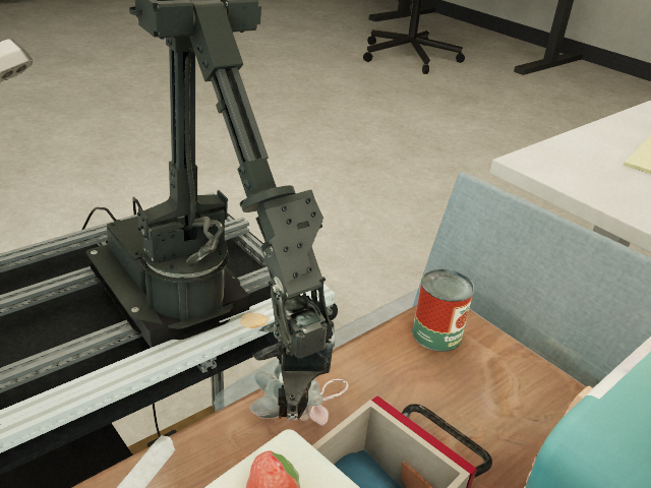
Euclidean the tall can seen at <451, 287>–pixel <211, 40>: 40.3 centimetres.
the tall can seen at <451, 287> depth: 77.0 centimetres.
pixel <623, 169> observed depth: 112.4 centimetres.
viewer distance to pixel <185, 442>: 64.8 centimetres.
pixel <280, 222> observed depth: 53.8 centimetres.
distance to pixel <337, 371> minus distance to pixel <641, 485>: 27.6 centimetres.
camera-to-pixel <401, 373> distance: 75.1 centimetres.
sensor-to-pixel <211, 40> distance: 55.0 centimetres.
